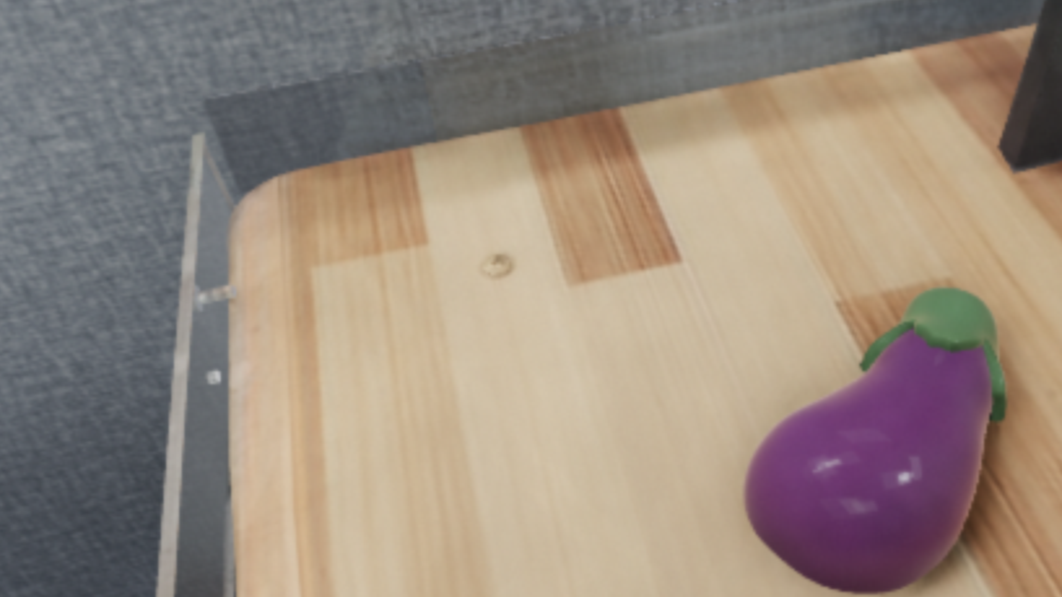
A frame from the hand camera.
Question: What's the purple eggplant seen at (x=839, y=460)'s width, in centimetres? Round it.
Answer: approximately 3 cm

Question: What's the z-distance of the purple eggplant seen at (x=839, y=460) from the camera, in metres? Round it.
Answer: approximately 0.19 m

